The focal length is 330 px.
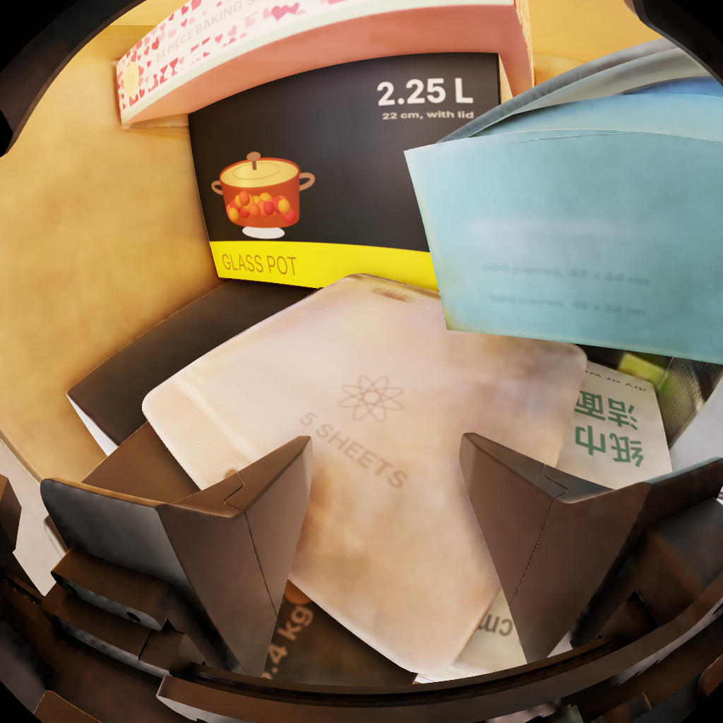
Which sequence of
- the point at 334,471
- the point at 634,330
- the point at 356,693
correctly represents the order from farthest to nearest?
the point at 334,471 → the point at 634,330 → the point at 356,693

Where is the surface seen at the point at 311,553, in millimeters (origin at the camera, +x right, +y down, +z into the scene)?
(-15, 60, 90)

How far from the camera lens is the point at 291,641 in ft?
0.25

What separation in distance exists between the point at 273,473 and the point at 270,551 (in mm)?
18

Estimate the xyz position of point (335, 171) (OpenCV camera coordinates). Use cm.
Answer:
(-1.9, -13.4, 20.7)

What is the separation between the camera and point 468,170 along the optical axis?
6.9cm

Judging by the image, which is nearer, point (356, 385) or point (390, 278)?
point (356, 385)

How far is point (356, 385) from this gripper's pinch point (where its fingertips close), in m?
0.04

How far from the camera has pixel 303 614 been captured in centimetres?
8.3

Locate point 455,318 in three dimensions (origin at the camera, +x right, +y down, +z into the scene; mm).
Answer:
(30, -14, 102)

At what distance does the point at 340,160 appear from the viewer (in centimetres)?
20.1

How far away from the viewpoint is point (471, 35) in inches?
3.80

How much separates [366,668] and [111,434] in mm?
184

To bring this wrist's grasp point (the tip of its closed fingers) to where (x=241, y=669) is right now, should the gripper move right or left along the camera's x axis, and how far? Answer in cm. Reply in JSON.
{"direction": "left", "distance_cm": 3.3}

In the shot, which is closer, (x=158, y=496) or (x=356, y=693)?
(x=356, y=693)

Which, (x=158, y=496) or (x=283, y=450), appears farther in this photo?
(x=158, y=496)

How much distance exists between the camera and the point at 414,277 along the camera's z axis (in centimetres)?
22.9

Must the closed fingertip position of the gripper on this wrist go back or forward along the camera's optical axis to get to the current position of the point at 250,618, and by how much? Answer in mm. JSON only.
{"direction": "back", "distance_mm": 56}

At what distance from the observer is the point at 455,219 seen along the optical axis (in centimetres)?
8.0

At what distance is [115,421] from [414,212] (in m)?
0.24

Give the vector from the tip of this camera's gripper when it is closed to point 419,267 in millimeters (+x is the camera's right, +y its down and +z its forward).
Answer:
(32, -95, 117)

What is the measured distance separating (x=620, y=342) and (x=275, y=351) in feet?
0.48

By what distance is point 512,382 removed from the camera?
0.478ft

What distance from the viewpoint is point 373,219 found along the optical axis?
0.22 meters

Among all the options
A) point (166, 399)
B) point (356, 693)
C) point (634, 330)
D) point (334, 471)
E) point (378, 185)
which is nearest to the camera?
point (356, 693)

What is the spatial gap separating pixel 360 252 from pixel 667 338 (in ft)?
0.68

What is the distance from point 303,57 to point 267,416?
0.653 ft
